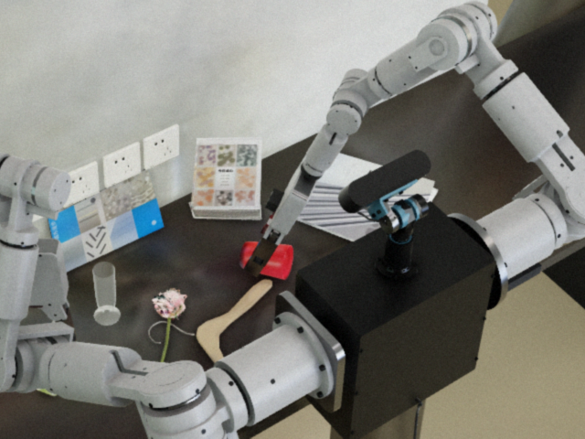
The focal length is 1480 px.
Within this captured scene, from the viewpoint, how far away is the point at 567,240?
2.651 meters

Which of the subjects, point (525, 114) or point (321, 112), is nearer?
point (525, 114)

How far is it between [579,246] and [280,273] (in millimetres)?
684

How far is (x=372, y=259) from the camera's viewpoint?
2394 mm

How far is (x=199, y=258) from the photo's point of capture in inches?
125.60

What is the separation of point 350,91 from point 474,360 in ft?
1.917

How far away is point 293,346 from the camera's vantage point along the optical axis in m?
2.317

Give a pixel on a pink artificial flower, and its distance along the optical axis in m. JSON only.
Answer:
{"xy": [166, 302], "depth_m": 3.033}

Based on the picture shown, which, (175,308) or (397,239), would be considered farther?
(175,308)

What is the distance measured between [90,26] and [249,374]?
877mm

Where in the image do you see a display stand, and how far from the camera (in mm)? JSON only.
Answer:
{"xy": [212, 191], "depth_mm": 3244}

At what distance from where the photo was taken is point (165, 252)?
3.198 meters

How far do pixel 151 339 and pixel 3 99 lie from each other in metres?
0.581

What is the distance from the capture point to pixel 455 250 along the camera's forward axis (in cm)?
241.5

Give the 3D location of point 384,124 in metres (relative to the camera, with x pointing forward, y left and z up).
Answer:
(3.515, -0.218, 0.224)

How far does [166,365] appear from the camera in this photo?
2.292m

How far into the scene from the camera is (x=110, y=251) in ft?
10.472

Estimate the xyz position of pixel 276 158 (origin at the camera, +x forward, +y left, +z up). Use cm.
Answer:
(341.8, 3.7, 14.0)

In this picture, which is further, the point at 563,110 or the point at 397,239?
the point at 563,110

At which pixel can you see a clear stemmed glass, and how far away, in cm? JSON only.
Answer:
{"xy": [109, 310], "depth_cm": 302.8}
